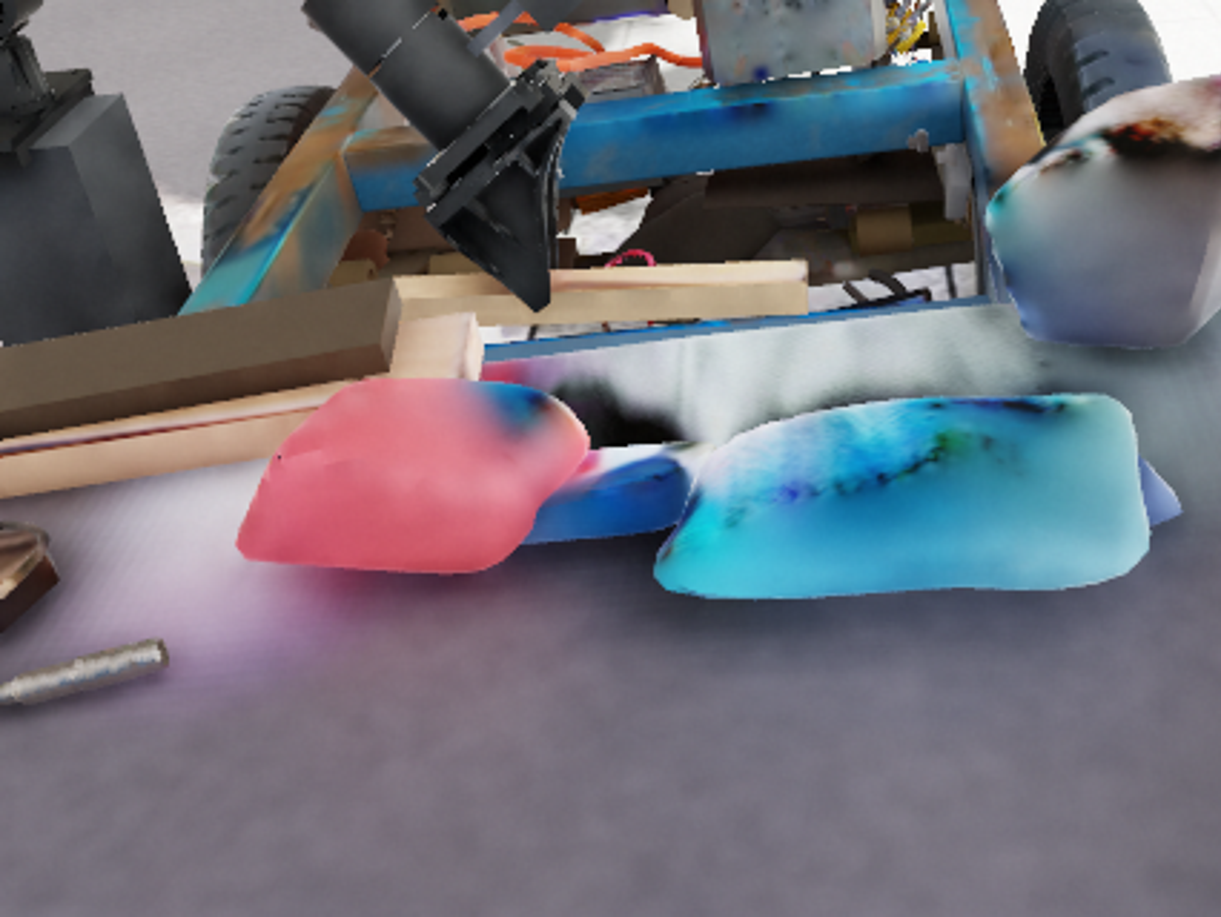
Q1. In terms of distance to the camera, which is greater: the rounded block at 1185,187 or the narrow wooden strip at 589,287? Use a full sentence.
A1. Of the pair the rounded block at 1185,187 and the narrow wooden strip at 589,287, the one farther out is the narrow wooden strip.

Q2. How long is it, the blue cloth at 1033,522? Use a full sentence.
A2. Measured along its longest side, the blue cloth at 1033,522 is about 13.4 centimeters.

Q3. From where this photo was taken, how far away is the blue cloth at 1033,522? Use a full sentence.
A3. The z-distance from the camera to the blue cloth at 1033,522 is 39.2 centimeters.

